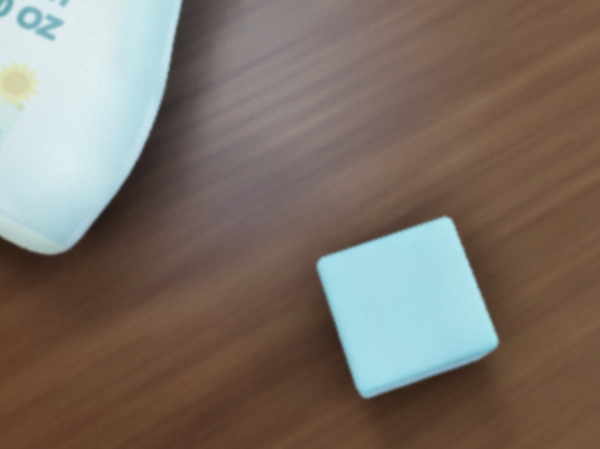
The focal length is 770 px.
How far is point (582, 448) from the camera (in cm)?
14.0
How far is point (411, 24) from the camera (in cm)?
16.4
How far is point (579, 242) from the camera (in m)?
0.150
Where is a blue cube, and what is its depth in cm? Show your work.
Pixel: (411, 330)
Opposite edges: (384, 236), (430, 375)
Span in pixels = √((430 − 384)² + (375 − 236)²) = 146 px
True span ≈ 2.4 cm
Depth = focal length × true span / span in pixels = 770 × 2.4 / 146 = 12.7 cm
